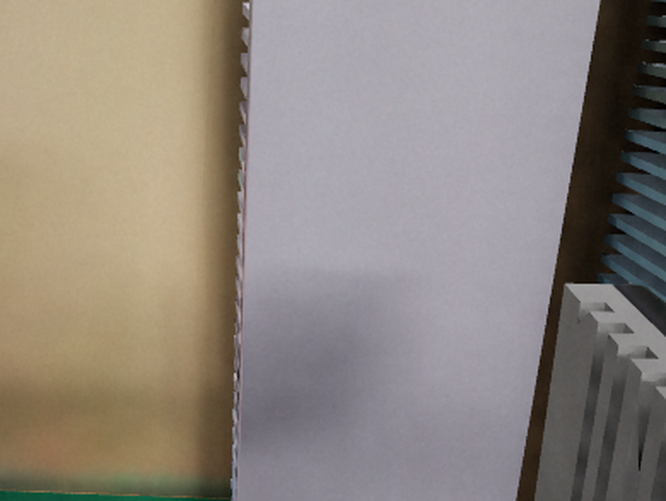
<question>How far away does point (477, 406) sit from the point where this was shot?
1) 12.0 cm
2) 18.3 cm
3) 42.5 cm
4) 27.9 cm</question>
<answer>1</answer>
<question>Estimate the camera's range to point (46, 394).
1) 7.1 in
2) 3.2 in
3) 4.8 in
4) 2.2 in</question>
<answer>3</answer>
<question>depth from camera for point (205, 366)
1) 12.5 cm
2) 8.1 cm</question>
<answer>1</answer>
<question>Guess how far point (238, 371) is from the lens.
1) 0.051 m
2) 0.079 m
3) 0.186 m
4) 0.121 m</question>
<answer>4</answer>
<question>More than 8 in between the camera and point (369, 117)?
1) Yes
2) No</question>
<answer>2</answer>
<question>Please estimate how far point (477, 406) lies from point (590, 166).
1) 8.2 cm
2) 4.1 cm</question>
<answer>2</answer>
